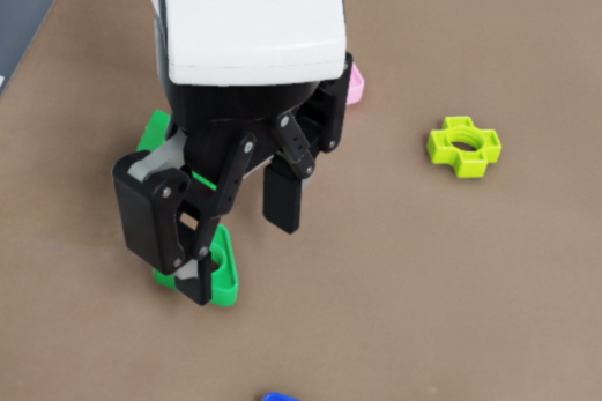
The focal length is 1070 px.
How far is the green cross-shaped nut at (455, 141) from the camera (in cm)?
69.7
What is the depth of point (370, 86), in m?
0.75
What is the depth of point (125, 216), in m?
0.48
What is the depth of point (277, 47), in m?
0.37
